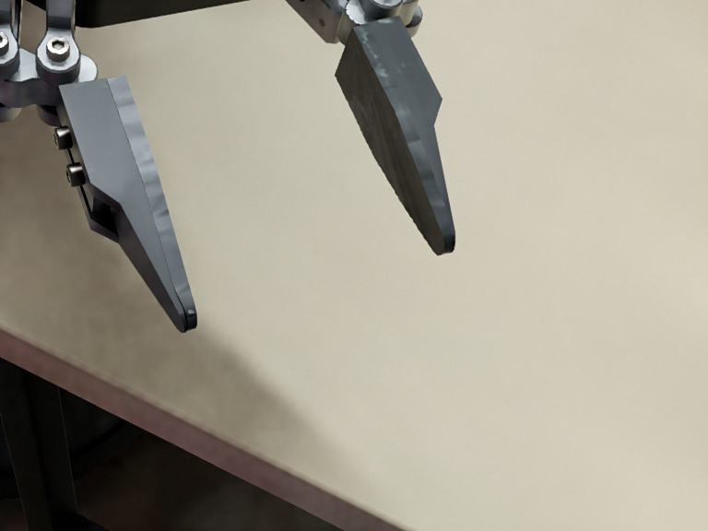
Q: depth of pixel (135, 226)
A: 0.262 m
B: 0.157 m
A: A
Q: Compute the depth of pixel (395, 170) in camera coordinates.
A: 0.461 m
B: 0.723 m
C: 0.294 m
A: C
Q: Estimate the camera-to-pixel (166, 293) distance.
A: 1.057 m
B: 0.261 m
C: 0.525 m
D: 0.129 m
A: B
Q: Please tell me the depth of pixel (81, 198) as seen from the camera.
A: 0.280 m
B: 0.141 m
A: A
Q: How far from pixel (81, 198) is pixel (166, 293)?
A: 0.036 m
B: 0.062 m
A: A
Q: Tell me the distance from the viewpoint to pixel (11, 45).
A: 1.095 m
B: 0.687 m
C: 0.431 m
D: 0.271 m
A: D
